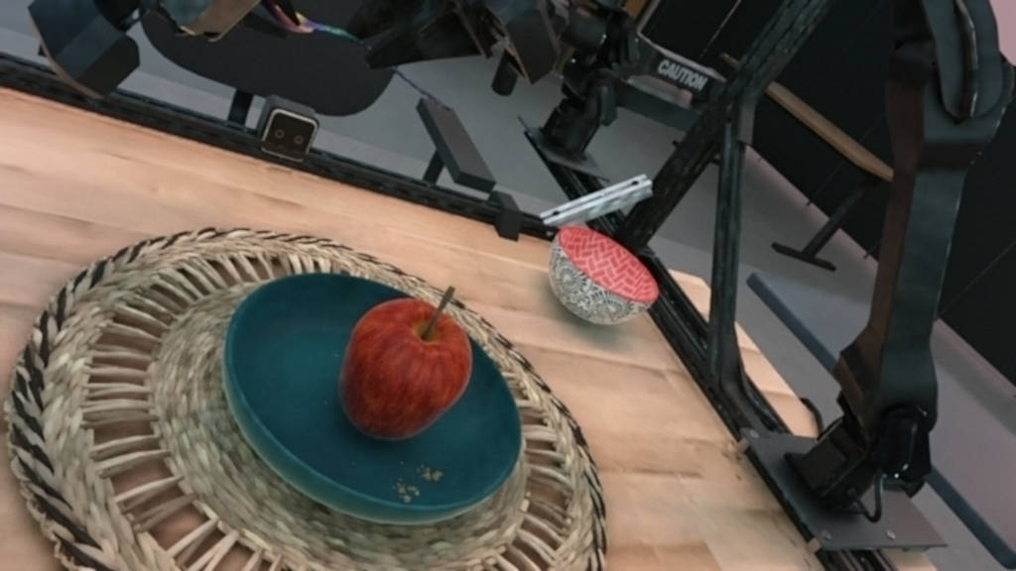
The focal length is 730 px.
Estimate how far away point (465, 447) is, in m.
0.488
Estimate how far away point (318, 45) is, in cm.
131.6
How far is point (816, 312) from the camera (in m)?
1.396
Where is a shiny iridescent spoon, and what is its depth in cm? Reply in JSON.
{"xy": [281, 16], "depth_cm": 42.1}
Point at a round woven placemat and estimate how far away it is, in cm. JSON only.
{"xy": [202, 437], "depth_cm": 39.8}
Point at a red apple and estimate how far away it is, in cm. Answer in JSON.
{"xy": [395, 377], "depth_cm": 40.5}
